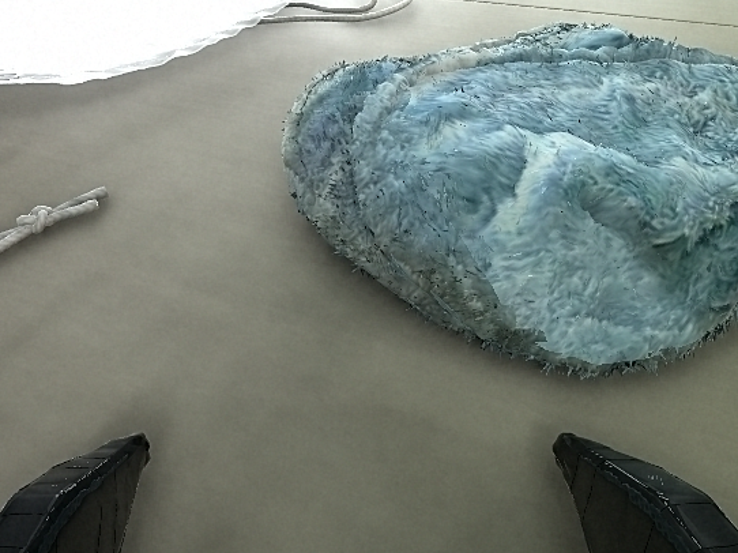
nearer item, the spot at x=36, y=106 vs the blue towel at x=569, y=135: The blue towel at x=569, y=135.
depth at the spot at x=511, y=271: 0.123 m.
spatial distance the spot at x=36, y=106 to the blue towel at x=569, y=135: 0.227 m.
the spot at x=511, y=271–the spot at x=251, y=450 distance: 0.068 m.
